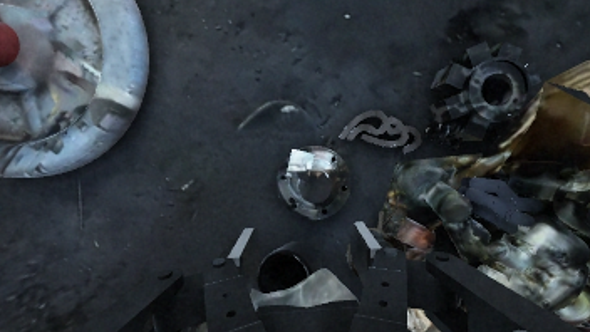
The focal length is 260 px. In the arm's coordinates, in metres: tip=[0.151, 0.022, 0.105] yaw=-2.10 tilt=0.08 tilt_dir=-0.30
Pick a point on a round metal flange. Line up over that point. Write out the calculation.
Round metal flange: at (302, 171)
Where the gripper would land: (305, 207)
Offset right in the image ≈ 0.000 m
Offset up in the image ≈ 0.035 m
Image right, in the arm's axes = (cos(yaw), sin(yaw)) = (cos(-2.10), sin(-2.10)) = (-0.505, -0.863)
Image up, in the arm's axes = (-sin(yaw), cos(yaw)) = (0.863, -0.505)
Move = offset right · image right + offset up · image up = 0.000 · (-0.505, -0.863) + 0.035 · (0.863, -0.505) = (0.030, -0.018) m
Goal = tip + move = (0.151, 0.022) + (0.030, -0.018) = (0.181, 0.004) m
Distance to move = √(0.030² + (-0.018)²) = 0.035 m
Lined up to begin with (within 0.02 m)? 0.035 ≥ 0.02, so no
